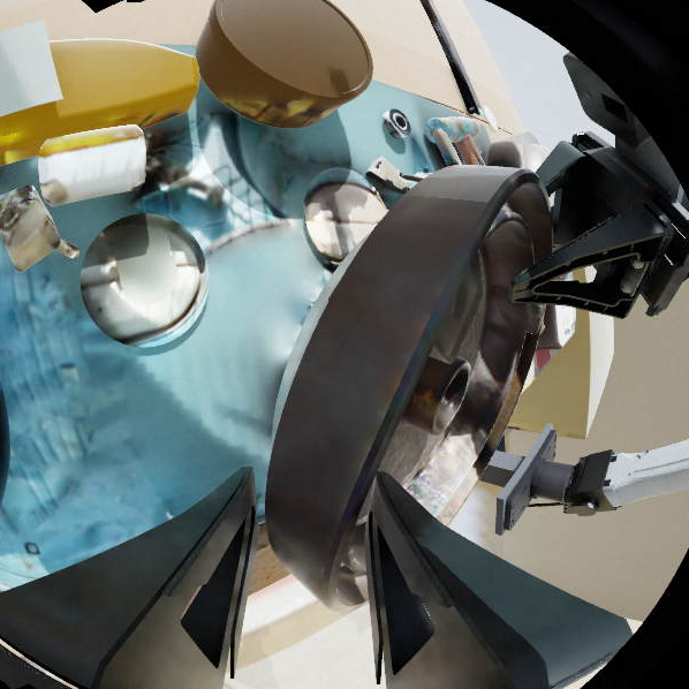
- Compute the up-down displacement of the brown round tub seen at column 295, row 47 from the gripper's pointing axis in the gripper's frame. Answer in m.
= up 0.186
- From the end effector's own viewpoint, up or down to point at the shiny silver disc seen at column 168, row 285?
= up
- What planar move lines the claw up with the flat light-grey square, no forward motion, in m?
= left 0.120, up 0.148
- L/R offset to the shiny silver disc seen at column 168, row 285 from the tips, in m?
= left 0.074
